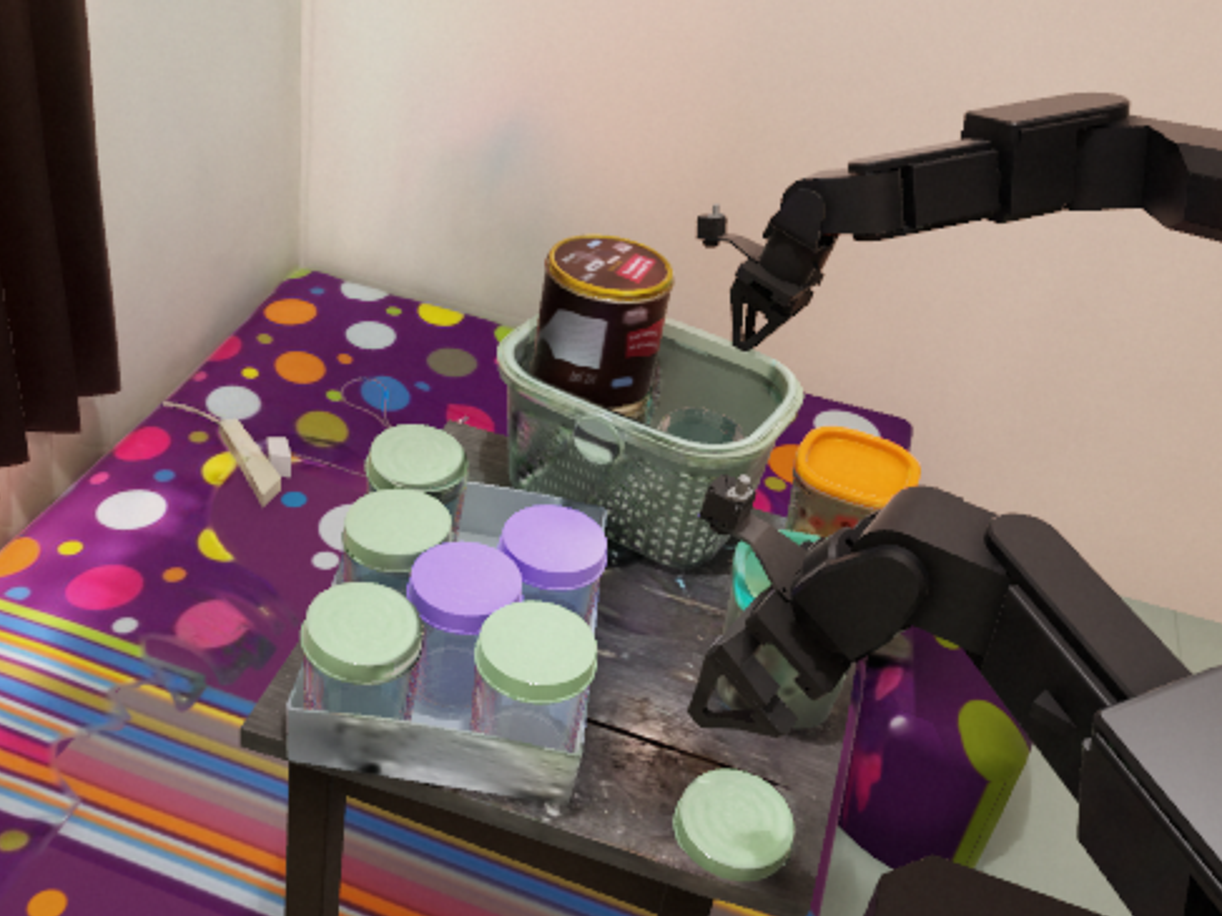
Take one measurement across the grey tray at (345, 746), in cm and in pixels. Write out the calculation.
True span: about 24.6 cm
Edges: (286, 714), (581, 754)
Span in the image = sqrt((581 - 286)^2 + (754 - 714)^2) = 298 px
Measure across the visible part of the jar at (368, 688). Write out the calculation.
True span: about 8.8 cm
Edges: (304, 687), (416, 690)
Span in the image = sqrt((416 - 304)^2 + (690 - 687)^2) = 112 px
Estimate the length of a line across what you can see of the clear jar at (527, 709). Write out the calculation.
True span: about 8.9 cm
Edges: (472, 700), (581, 719)
Span in the image = sqrt((581 - 472)^2 + (719 - 700)^2) = 111 px
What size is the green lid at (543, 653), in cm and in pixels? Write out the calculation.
True span: about 9.6 cm
Edges: (474, 653), (597, 653)
Span in the image = 597 - 474 = 123 px
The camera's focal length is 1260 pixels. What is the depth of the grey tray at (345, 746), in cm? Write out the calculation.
Distance = focal length * true span / span in the image = 1260 * 24.6 / 298 = 104.0 cm
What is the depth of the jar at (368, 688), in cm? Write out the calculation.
Distance = focal length * true span / span in the image = 1260 * 8.8 / 112 = 99.0 cm
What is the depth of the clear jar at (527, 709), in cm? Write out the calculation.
Distance = focal length * true span / span in the image = 1260 * 8.9 / 111 = 101.0 cm
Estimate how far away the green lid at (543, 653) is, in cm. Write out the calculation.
Distance = focal length * true span / span in the image = 1260 * 9.6 / 123 = 98.3 cm
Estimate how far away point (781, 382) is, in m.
1.314
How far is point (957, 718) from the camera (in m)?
1.847
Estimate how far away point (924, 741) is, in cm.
182.9
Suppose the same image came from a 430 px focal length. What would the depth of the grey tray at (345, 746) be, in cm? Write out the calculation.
Distance = focal length * true span / span in the image = 430 * 24.6 / 298 = 35.5 cm
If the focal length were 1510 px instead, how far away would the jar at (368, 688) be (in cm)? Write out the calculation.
Distance = focal length * true span / span in the image = 1510 * 8.8 / 112 = 118.6 cm
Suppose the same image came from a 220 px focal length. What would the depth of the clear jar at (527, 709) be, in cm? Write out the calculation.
Distance = focal length * true span / span in the image = 220 * 8.9 / 111 = 17.6 cm
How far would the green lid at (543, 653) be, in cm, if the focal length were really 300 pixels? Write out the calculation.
Distance = focal length * true span / span in the image = 300 * 9.6 / 123 = 23.4 cm
